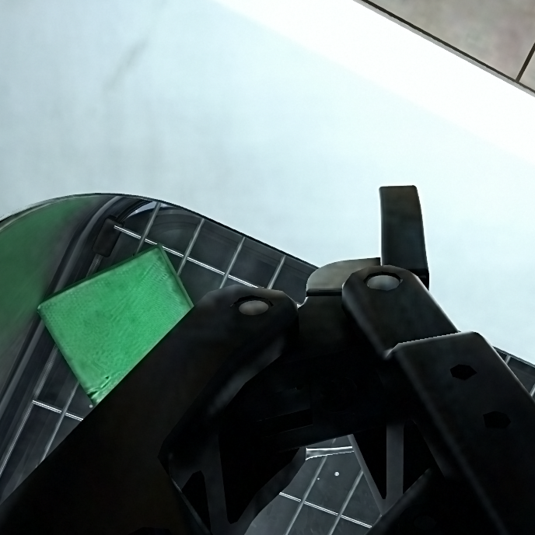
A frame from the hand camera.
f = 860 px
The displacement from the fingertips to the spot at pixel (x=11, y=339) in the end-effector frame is 21.9 cm to the left, 17.6 cm down and 24.4 cm forward.
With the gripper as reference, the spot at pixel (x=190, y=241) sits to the left.
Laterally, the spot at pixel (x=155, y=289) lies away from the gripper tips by 15.0 cm to the left.
